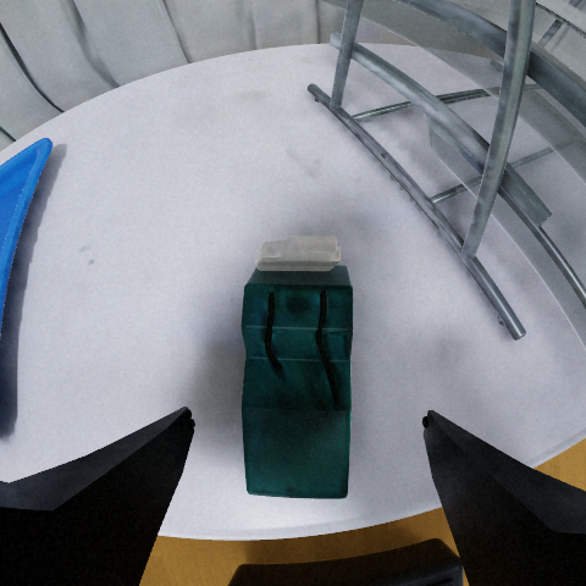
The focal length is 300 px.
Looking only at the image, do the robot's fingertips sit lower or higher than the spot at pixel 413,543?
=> higher
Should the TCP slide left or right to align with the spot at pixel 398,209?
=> right
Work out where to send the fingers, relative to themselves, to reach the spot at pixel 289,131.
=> left: 2.1 centimetres, up: 13.1 centimetres, forward: 16.2 centimetres
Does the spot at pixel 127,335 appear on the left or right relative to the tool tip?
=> left
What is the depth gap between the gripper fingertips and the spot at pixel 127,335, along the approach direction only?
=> 7.0 centimetres
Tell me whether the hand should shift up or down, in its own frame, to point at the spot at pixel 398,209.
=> up
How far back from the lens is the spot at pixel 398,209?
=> 18.5 centimetres
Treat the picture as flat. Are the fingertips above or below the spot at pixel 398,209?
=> below
